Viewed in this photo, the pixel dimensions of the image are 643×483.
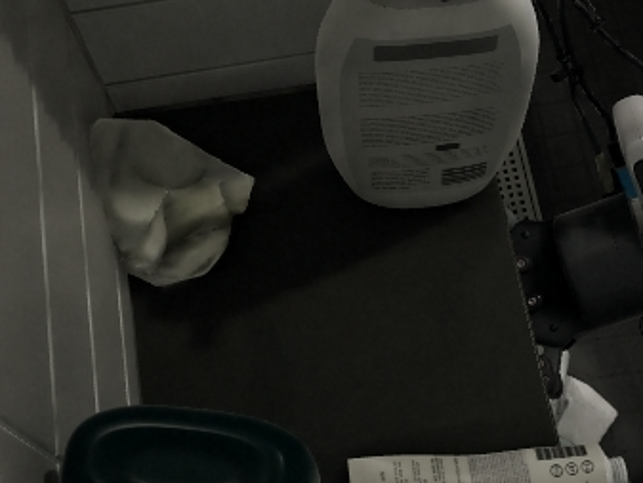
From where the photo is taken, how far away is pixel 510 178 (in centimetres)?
165.1

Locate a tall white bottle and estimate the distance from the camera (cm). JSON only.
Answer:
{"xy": [456, 50], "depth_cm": 50.6}

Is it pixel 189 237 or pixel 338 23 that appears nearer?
pixel 338 23

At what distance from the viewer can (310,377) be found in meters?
0.620

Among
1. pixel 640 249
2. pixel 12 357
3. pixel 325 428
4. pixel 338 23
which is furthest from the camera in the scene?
pixel 640 249

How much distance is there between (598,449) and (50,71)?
31.3 centimetres

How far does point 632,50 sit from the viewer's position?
1.721 meters

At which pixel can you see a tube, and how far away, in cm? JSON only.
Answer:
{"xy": [542, 476], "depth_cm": 57.0}

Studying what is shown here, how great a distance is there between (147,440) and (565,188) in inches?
52.50

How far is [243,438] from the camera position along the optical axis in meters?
0.381

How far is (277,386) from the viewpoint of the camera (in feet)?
2.033

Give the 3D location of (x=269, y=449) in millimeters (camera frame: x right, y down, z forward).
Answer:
(-16, 66, 380)

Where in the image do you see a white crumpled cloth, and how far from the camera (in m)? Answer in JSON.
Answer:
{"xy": [195, 203], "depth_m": 0.634}

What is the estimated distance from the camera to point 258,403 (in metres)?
0.617

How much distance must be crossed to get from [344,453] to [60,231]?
0.199 m

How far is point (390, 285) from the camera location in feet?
2.085

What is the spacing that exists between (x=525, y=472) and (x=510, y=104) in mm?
179

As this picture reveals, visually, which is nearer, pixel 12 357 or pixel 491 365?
pixel 12 357

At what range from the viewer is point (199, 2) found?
588mm

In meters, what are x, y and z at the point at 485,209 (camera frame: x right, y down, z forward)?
(0.091, -0.018, 0.648)
